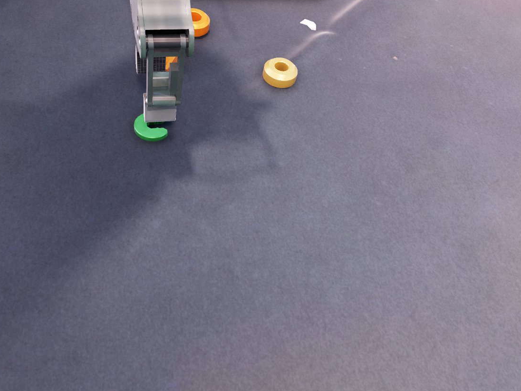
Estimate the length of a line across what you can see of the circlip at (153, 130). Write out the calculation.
Actual span ≈ 2.3 cm
Endpoints: (134, 123), (167, 135)
Span in the image = sqrt((167 - 134)^2 + (135 - 123)^2) = 35 px
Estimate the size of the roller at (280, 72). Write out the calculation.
Actual span ≈ 2.5 cm
Endpoints: (263, 68), (296, 76)
Span in the image = sqrt((296 - 263)^2 + (76 - 68)^2) = 34 px
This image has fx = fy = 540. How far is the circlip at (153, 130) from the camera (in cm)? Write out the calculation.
Distance = focal length * actual span / span in the image = 540 * 2.3 / 35 = 35.5 cm
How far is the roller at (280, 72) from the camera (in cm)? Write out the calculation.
Distance = focal length * actual span / span in the image = 540 * 2.5 / 34 = 39.7 cm
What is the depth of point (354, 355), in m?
0.285
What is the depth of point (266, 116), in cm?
38.5
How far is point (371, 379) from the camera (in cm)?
27.8
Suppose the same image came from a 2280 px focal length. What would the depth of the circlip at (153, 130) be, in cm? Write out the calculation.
Distance = focal length * actual span / span in the image = 2280 * 2.3 / 35 = 149.8 cm
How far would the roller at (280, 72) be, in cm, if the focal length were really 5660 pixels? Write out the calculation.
Distance = focal length * actual span / span in the image = 5660 * 2.5 / 34 = 416.2 cm
